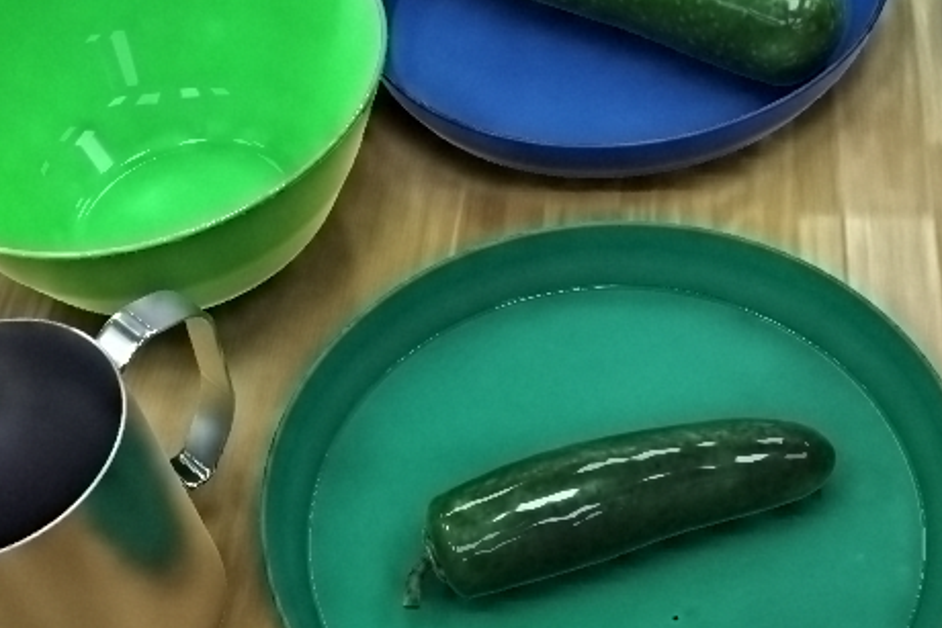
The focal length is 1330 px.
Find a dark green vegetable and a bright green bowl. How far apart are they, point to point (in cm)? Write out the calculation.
Dark green vegetable: pixel (662, 479), depth ≈ 33.6 cm
Bright green bowl: pixel (29, 105), depth ≈ 45.6 cm
Difference across the image ≈ 23.2 cm
Depth difference = 45.6 - 33.6 = 12.0 cm
Total distance = sqrt(difference across the image^2 + depth difference^2) = sqrt(23.2^2 + 12.0^2) = 26.1 cm
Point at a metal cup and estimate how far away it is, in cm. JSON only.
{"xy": [39, 553], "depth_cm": 29.0}
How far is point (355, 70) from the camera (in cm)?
42.2
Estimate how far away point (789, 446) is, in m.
0.34
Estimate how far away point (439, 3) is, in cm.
50.0
